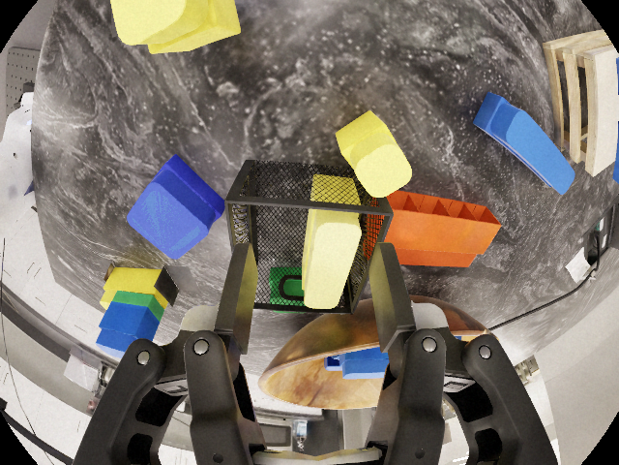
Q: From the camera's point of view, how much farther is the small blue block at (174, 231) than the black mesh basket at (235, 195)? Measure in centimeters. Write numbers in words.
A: four centimetres
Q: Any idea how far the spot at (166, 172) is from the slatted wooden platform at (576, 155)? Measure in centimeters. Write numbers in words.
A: thirty-six centimetres
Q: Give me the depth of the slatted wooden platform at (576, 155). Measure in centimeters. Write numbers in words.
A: twelve centimetres
